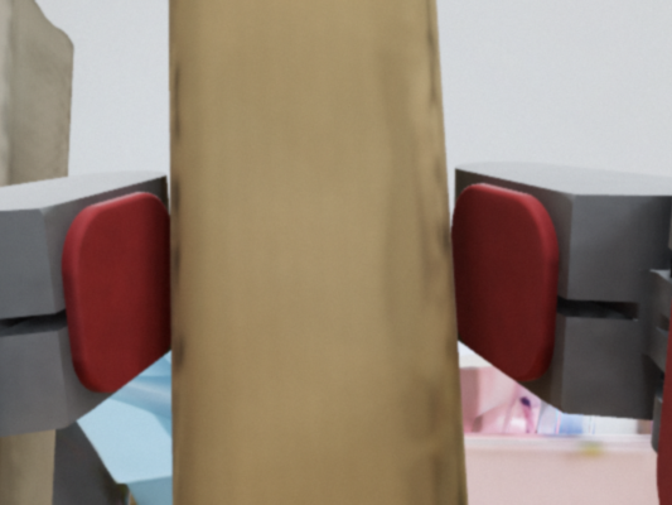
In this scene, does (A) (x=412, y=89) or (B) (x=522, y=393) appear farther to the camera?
(B) (x=522, y=393)

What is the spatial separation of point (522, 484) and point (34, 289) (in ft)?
1.49

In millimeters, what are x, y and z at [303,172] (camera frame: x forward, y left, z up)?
(120, 6, 14)

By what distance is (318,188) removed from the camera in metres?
0.12

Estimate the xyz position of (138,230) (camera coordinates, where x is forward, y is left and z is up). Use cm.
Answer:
(11.8, 3.4, 0.4)

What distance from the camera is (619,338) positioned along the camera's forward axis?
0.336 ft

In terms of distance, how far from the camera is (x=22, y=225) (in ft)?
0.32

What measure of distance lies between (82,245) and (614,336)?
0.263 feet

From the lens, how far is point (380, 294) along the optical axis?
0.12 m

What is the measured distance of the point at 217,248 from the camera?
0.12 meters

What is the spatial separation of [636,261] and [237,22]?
0.08 metres

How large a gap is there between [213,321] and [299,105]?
0.04 m

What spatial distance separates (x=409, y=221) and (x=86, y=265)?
0.05m

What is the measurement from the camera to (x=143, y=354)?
0.12m

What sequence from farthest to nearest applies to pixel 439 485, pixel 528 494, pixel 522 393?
pixel 522 393 → pixel 528 494 → pixel 439 485

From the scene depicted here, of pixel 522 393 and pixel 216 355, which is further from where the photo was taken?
pixel 522 393

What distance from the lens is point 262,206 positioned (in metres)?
0.12

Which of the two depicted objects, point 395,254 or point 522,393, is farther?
point 522,393

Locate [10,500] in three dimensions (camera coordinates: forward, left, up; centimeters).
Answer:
(21.6, 10.2, -7.7)

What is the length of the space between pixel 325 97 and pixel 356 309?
0.122 feet

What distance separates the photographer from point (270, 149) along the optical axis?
121mm

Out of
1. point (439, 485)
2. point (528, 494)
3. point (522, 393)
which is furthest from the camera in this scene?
point (522, 393)

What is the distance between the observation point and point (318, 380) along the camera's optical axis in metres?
0.12
